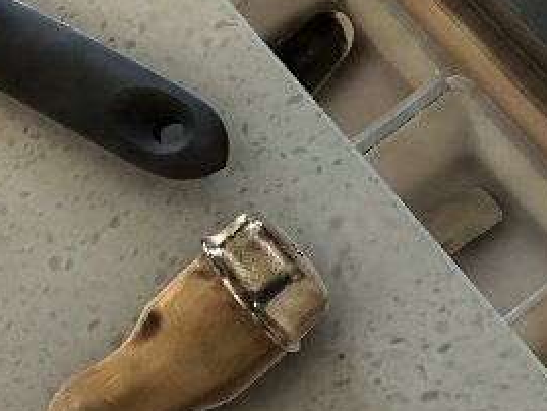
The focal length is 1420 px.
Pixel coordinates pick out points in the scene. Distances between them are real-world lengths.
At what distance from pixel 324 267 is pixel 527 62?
135 mm

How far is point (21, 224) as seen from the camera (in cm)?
44.1

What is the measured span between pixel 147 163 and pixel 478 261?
18.8cm

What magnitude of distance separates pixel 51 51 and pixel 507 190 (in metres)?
0.202

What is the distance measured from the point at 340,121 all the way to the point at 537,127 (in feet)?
0.406

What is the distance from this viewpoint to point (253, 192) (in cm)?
41.8

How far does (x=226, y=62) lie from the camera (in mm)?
442

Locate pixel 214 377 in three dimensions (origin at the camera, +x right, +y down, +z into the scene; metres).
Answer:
(-0.015, 0.044, 0.367)

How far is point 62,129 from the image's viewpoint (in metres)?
0.452

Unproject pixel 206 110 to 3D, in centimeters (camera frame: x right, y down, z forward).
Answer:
(-1.9, -2.7, 40.8)

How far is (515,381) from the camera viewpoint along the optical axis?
365 millimetres

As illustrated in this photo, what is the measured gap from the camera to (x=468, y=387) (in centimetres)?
36.9

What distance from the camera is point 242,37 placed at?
44.4cm

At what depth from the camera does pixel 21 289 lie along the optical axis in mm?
430
